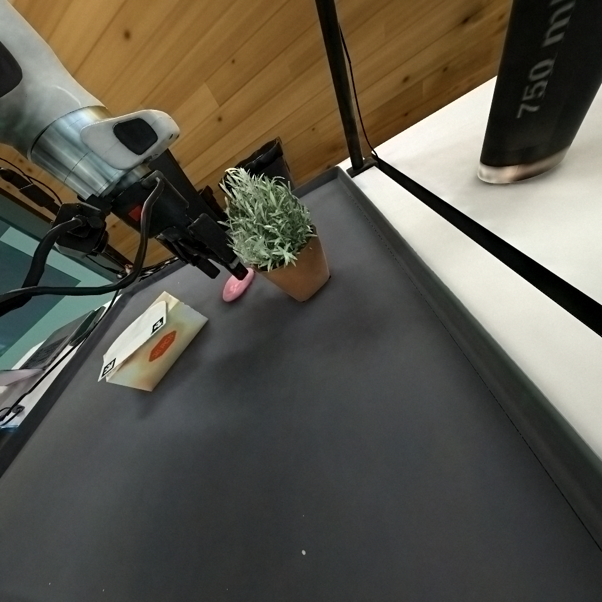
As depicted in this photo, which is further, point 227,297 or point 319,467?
point 227,297

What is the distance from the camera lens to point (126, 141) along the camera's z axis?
0.173 meters

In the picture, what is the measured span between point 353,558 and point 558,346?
0.595 ft

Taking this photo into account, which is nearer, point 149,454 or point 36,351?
point 149,454

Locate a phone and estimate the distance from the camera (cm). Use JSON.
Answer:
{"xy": [93, 318], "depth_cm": 68.2}

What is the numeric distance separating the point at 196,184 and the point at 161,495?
7.137 ft

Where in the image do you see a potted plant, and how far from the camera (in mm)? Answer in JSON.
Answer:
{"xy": [280, 241], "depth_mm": 170}

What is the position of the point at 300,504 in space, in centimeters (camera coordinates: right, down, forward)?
(-0.1, 14.4, 13.0)

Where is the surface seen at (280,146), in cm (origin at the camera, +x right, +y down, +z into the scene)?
(-14.1, -108.0, 128.0)

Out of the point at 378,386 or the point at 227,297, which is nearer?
the point at 378,386

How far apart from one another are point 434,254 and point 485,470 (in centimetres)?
17.8

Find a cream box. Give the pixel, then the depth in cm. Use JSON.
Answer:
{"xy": [166, 340], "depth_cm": 28.6}

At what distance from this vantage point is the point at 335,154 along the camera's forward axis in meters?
1.597

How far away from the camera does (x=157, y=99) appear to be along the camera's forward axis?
131.4cm

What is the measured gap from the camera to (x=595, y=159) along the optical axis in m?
0.187

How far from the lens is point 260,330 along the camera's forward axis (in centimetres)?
25.1

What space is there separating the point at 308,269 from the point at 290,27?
6.135ft

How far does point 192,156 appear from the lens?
1562 millimetres

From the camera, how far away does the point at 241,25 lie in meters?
1.106

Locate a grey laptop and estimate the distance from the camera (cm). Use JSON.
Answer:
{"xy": [59, 338], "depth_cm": 76.1}

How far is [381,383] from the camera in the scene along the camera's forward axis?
15.0cm
